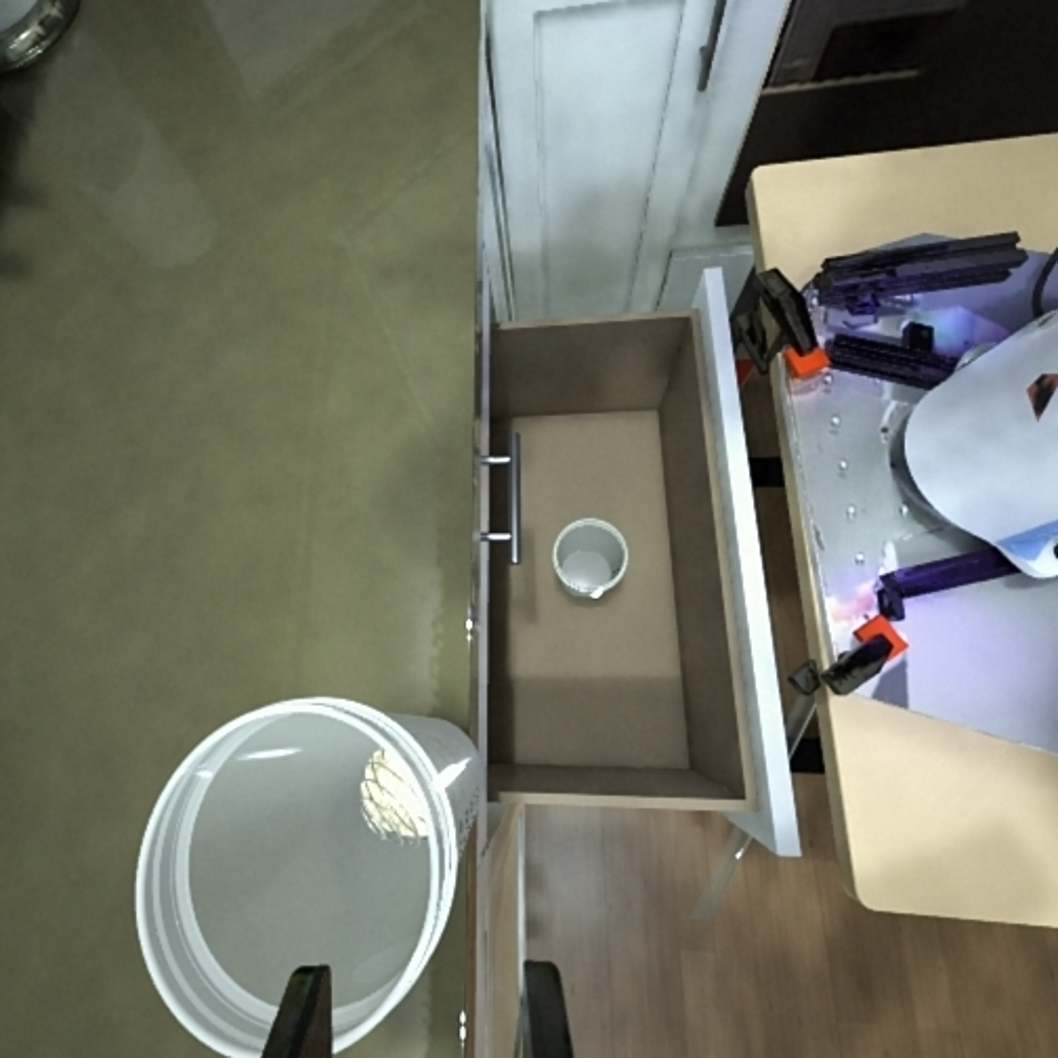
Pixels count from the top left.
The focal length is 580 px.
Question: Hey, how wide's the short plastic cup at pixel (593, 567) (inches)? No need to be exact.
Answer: 4 in

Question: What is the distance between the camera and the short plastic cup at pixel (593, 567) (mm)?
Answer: 836 mm

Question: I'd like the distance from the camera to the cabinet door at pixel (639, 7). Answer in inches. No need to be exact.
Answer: 26 in

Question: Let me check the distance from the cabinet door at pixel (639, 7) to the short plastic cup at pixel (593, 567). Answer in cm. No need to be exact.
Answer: 68 cm

